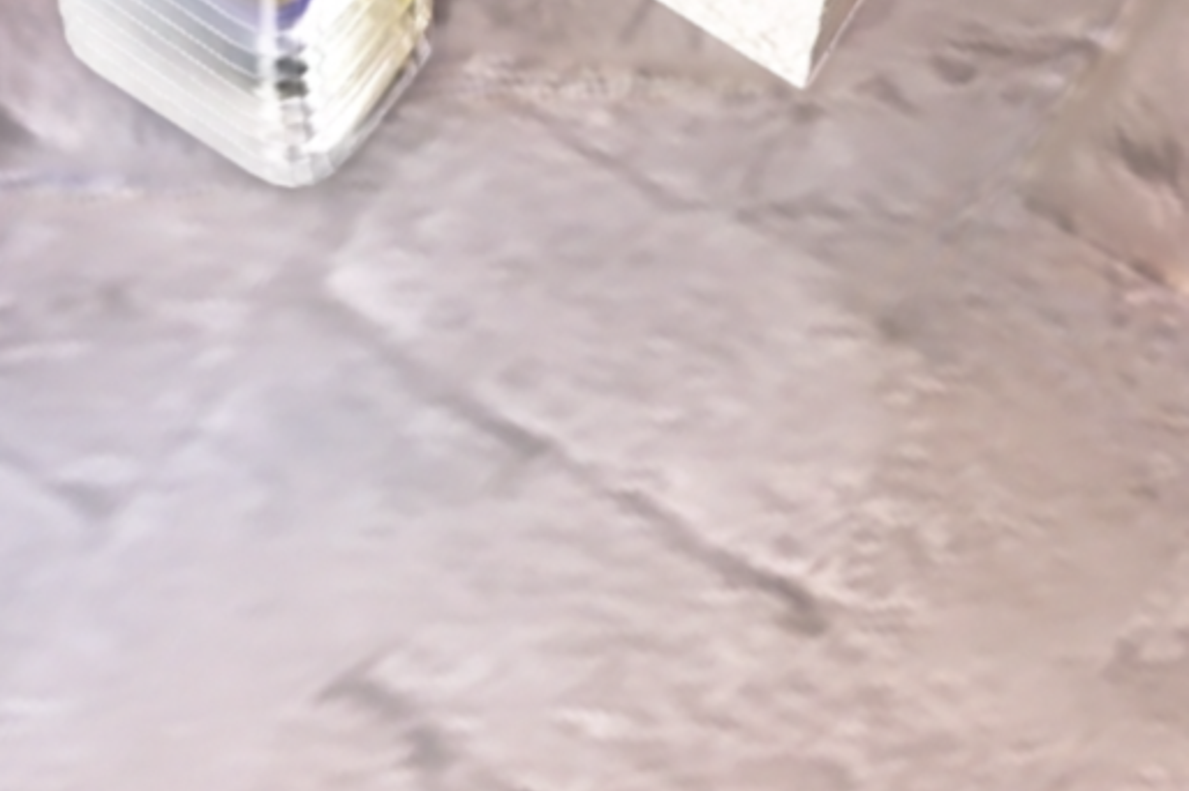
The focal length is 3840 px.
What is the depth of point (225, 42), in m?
1.50
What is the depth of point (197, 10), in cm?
148.4
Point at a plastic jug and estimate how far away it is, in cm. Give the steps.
Position in the image: (327, 86)
Edge pixels: (58, 0), (432, 6)
Size in pixels = √((432 - 58)² + (6 - 0)²) = 374 px
Actual size ≈ 15.4 cm
Depth = focal length × actual size / size in pixels = 3840 × 15.4 / 374 = 158.1 cm
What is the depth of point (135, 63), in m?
1.59
